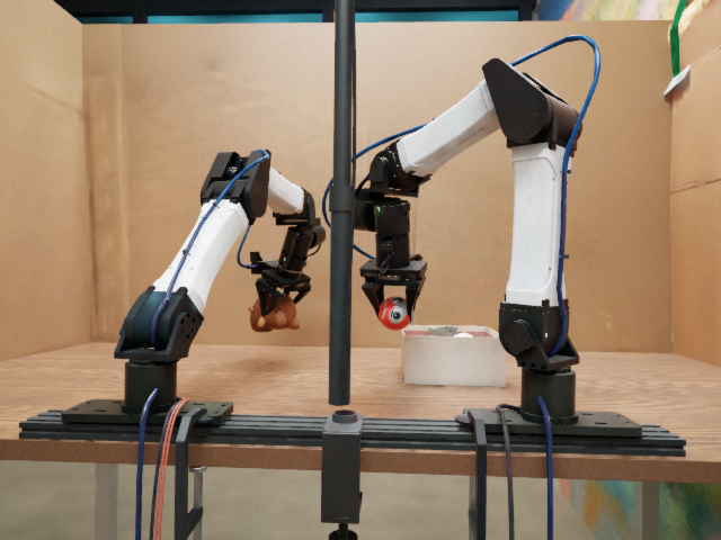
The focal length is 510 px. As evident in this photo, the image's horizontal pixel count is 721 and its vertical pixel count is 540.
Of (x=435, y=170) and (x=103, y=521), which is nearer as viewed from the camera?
(x=435, y=170)

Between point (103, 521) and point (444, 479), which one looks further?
point (444, 479)

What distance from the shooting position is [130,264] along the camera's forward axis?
143.1 centimetres

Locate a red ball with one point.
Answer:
(395,315)

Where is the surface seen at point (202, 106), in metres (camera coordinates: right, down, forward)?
(-0.443, -0.459, 1.423)

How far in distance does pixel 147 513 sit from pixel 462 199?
1729 mm

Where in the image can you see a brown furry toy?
(273, 321)

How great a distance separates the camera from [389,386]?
3.065 ft

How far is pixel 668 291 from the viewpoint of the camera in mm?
1370

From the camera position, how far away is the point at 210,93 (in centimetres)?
142.3

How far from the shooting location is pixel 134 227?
4.692 feet

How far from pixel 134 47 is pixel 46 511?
1800 millimetres

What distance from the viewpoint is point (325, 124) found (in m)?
1.410

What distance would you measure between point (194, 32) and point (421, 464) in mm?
1333

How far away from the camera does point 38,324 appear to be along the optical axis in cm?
124.1

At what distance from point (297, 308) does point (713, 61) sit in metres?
1.192

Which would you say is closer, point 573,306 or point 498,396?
point 498,396

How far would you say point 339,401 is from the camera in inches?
24.10

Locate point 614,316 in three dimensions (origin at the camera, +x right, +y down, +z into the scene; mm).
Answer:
(688, 127, 1376)
